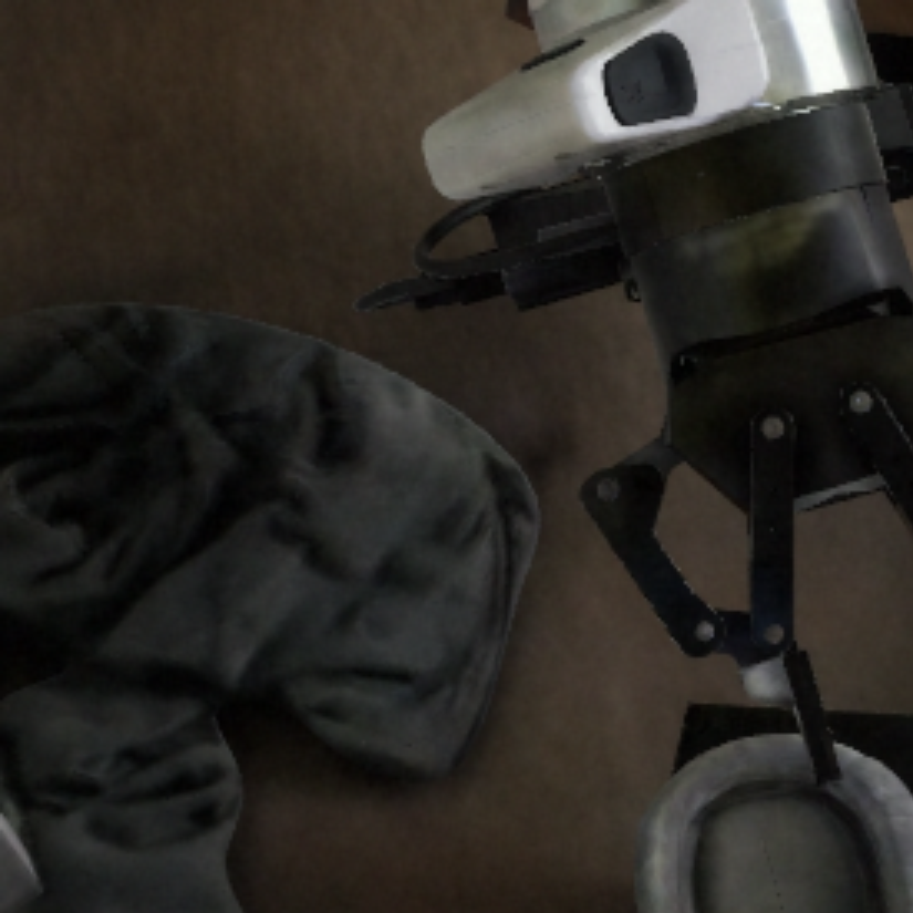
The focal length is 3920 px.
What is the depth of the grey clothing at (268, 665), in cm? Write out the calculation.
Actual span ≈ 24.7 cm
Endpoints: (63, 665), (501, 665)
Span in pixels = 501 - 63 = 438 px
Depth = focal length · actual span / span in pixels = 3920 · 24.7 / 438 = 221.1 cm
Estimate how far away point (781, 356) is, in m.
1.08
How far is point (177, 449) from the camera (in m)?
2.18
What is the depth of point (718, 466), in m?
1.08
